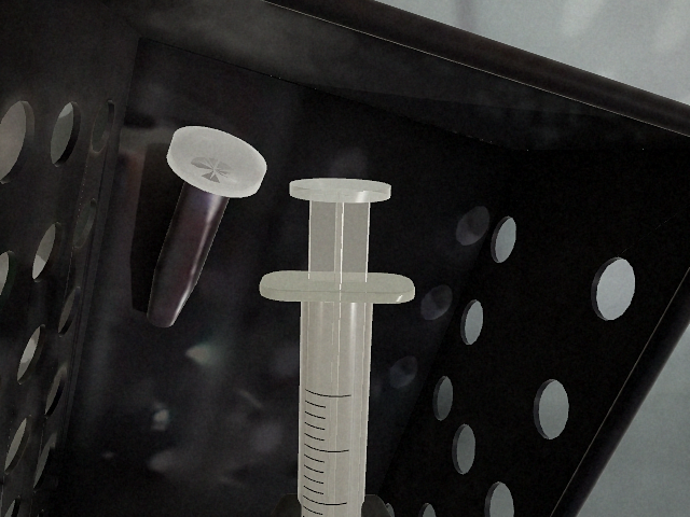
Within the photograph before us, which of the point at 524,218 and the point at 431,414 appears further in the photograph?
the point at 431,414

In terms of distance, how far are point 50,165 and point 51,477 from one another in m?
0.125

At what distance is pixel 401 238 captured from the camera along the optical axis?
0.185m

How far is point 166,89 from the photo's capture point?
0.550ft

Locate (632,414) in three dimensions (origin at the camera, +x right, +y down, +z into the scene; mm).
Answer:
(52, 28, 119)

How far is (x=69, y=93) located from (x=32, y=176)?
1.9 centimetres

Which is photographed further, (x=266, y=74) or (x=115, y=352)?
(x=115, y=352)

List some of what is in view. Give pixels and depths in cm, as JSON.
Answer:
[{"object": "clear syringe", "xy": [342, 439], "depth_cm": 9.4}, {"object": "dark capped tube", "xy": [203, 206], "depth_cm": 16.3}]

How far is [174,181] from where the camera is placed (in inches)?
6.98

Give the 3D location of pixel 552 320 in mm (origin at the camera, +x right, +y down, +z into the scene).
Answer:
(47, 14, 148)

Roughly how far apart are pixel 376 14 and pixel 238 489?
0.179 metres

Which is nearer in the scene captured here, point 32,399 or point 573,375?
point 573,375

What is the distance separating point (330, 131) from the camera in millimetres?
173

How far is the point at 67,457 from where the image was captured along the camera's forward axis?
21.3 centimetres

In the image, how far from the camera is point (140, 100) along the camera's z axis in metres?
0.169

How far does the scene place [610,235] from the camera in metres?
0.134

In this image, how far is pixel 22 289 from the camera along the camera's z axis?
13.0cm

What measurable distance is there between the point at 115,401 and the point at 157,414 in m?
0.014
